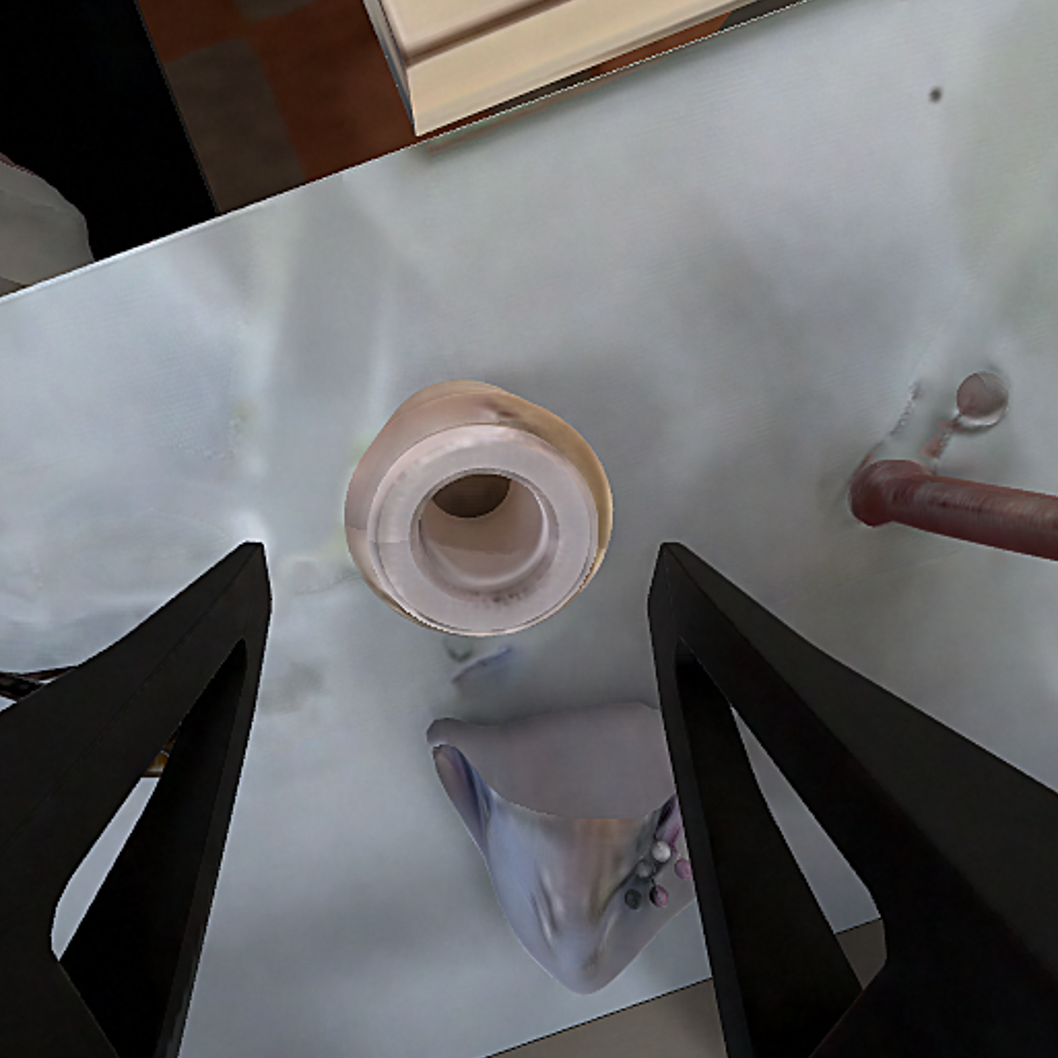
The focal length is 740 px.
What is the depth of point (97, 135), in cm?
49.8
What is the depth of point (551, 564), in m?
0.09
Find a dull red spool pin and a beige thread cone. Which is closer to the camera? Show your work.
Dull red spool pin: at (908, 504), depth ≈ 18.7 cm
Beige thread cone: at (477, 496), depth ≈ 14.6 cm
Depths: 14.6 < 18.7
Closer: beige thread cone
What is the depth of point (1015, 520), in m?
0.15
